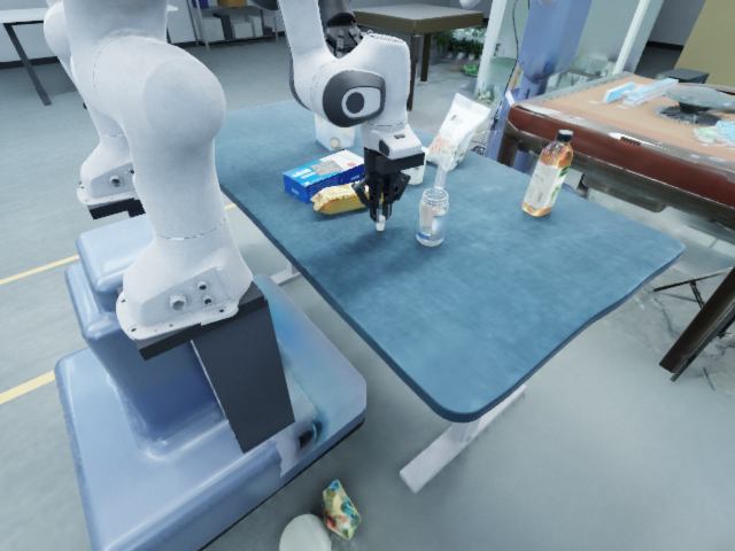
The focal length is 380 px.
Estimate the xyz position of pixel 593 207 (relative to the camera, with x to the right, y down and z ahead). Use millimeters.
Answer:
(560, -169, 951)

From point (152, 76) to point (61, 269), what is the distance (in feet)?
6.657

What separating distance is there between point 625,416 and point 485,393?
1.112m

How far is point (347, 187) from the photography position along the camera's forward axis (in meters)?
0.917

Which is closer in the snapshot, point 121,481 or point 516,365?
point 516,365

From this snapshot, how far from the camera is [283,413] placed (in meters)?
0.928

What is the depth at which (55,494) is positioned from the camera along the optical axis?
1132 millimetres

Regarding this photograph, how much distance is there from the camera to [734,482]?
1166mm

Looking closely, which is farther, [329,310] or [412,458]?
[329,310]

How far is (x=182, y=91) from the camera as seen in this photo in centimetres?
39.8

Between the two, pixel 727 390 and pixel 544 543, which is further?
pixel 727 390

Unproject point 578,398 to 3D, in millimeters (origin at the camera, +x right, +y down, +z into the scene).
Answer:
(759, 445, 1381)

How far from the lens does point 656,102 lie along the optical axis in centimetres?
161.7

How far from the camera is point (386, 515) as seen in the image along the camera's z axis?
1093mm

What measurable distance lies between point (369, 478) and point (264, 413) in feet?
1.579

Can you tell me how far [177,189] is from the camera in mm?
512

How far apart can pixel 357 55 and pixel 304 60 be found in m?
0.105
